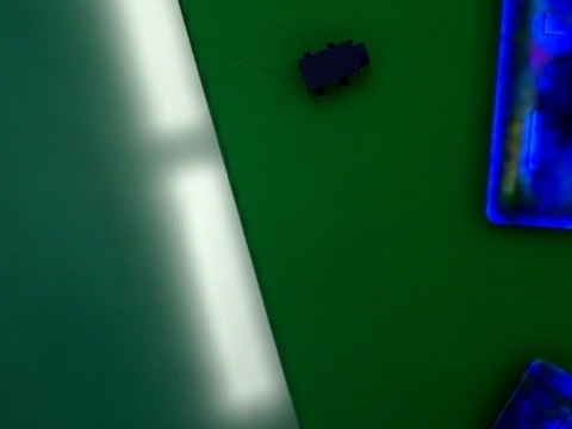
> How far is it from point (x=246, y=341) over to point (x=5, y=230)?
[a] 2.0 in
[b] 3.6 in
a
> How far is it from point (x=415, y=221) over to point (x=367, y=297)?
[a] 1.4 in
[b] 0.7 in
b
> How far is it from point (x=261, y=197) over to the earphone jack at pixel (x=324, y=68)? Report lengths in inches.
1.1 in
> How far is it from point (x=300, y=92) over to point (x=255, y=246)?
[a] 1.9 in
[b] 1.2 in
b
